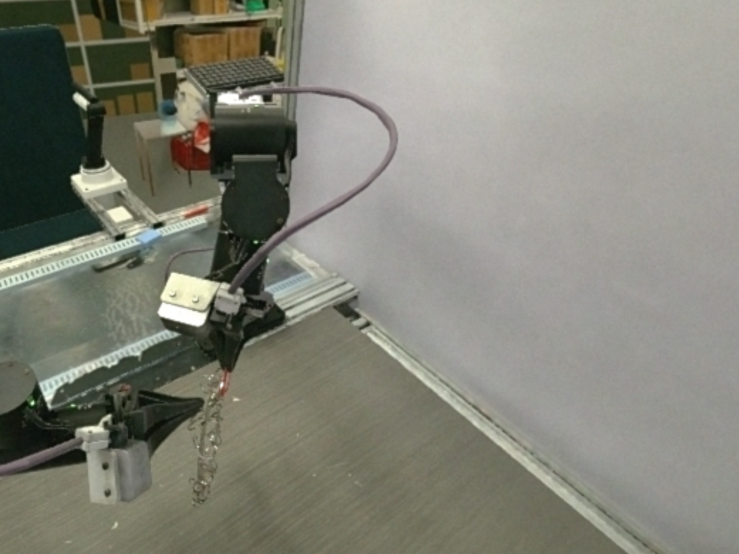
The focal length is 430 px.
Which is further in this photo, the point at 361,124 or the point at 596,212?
the point at 361,124

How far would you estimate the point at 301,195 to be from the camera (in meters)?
1.089

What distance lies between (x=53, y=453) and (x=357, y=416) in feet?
1.892

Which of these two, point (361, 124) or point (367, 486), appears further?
point (361, 124)

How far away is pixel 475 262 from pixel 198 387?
0.540 m

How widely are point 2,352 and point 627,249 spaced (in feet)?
3.437

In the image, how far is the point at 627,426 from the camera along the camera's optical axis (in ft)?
2.533

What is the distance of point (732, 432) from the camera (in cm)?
69.2

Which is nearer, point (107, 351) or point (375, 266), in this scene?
point (107, 351)

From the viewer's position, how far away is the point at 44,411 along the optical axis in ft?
1.015

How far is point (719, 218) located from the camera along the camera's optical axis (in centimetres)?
62.3

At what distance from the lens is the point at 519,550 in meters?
0.678

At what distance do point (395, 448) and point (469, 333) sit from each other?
265 mm

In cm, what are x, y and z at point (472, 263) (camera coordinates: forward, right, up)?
(84.2, 14.5, 2.0)

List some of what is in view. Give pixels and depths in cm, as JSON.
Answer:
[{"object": "silver keyring", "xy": [201, 475], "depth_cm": 46.0}]

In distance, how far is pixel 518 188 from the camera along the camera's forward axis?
0.747m

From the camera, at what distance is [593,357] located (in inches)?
30.19

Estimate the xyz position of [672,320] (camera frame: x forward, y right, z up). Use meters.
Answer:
(0.686, 0.340, -0.058)
